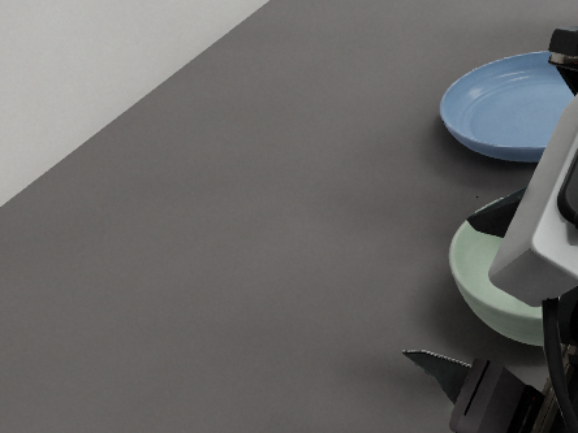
1. Could you figure out which of the spot at 64,60 and the spot at 556,111 is farther away? Reply in plain English.
The spot at 64,60 is more distant.
2. Looking at this photo, what's the depth of the spot at 85,321 (cm)? A rough figure will do. Reply in plain English.
Roughly 57 centimetres from the viewpoint.
3. What's the distance to the spot at 177,112 from the camera position (cm)? A rough figure will do. Reply in plain English.
Estimated at 87 centimetres.
